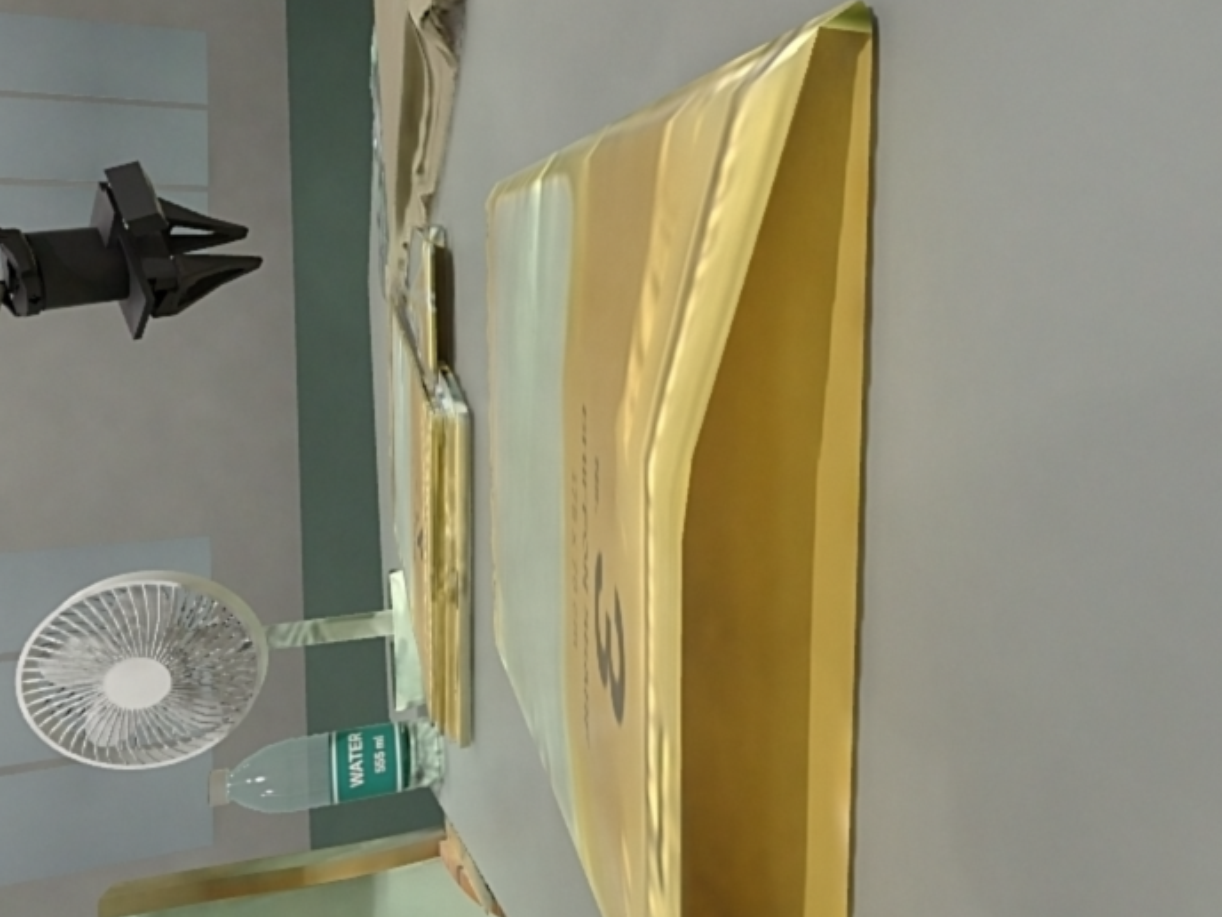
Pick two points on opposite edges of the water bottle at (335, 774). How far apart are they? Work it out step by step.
Actual span ≈ 6.3 cm
Edge pixels: (329, 732), (340, 803)
Span in pixels = √((340 - 329)² + (803 - 732)²) = 72 px
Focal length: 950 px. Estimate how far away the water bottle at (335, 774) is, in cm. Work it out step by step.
Distance = focal length × actual span / span in pixels = 950 × 6.3 / 72 = 83.1 cm
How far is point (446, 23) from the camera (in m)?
0.561
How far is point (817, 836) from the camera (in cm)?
16.3
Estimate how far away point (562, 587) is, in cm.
28.7
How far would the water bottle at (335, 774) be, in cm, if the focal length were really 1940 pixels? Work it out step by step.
Distance = focal length × actual span / span in pixels = 1940 × 6.3 / 72 = 169.8 cm
